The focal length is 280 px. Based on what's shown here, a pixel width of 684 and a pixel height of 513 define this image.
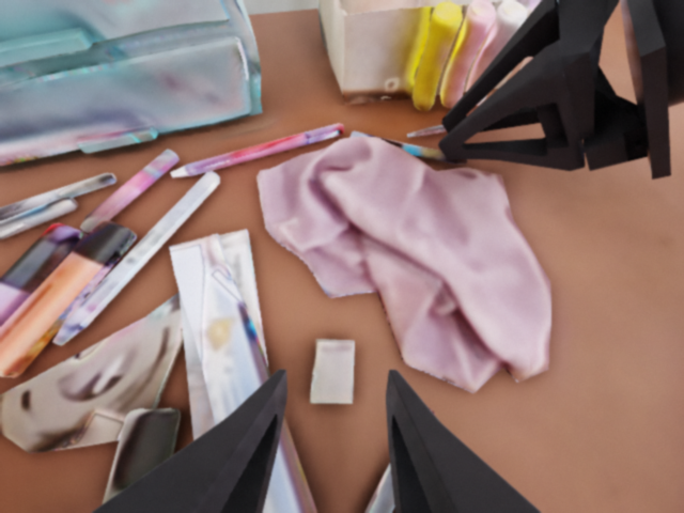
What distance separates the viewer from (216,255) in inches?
6.93

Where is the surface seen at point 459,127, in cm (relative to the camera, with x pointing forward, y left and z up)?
(17.7, -7.4, 8.2)

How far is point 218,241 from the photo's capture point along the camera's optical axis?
18.1cm

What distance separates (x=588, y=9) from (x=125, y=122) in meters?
0.286

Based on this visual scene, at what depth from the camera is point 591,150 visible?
13.9 cm

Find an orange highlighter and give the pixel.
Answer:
(36, 332)

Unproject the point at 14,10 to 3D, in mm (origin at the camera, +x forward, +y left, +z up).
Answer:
(145, 170, 128)

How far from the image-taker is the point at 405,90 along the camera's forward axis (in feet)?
0.802

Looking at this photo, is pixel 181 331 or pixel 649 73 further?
pixel 181 331

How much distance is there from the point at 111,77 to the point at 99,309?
148 millimetres

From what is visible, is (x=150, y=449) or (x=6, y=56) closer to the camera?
(x=150, y=449)

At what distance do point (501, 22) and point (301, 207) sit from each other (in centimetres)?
18.4

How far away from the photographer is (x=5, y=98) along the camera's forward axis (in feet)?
0.573

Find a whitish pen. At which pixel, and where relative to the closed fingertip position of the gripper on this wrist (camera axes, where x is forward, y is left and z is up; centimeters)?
(177, 213), offset (8.1, 10.9, 7.7)

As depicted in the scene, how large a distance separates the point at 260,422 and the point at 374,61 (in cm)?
25.0

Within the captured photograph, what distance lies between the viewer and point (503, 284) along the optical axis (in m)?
0.165

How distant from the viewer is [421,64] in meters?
0.211

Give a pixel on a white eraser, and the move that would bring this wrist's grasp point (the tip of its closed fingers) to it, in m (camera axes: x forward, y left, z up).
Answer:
[337, 353], offset (0.039, 0.001, -0.003)

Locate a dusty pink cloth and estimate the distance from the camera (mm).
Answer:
[347,205], 183 mm

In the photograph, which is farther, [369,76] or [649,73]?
[369,76]

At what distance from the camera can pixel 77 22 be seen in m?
0.155
